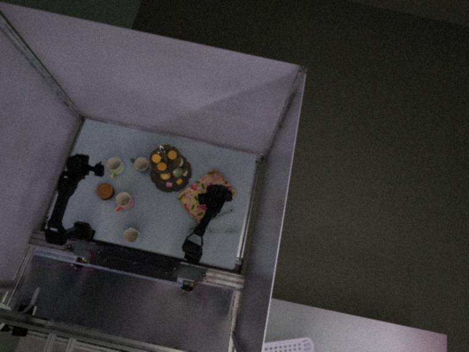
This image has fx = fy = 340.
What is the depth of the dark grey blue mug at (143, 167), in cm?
200.2
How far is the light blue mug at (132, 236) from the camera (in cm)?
185.1
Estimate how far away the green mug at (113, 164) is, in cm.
198.3
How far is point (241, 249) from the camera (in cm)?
200.3
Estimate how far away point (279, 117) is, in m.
1.625
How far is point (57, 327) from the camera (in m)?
0.939
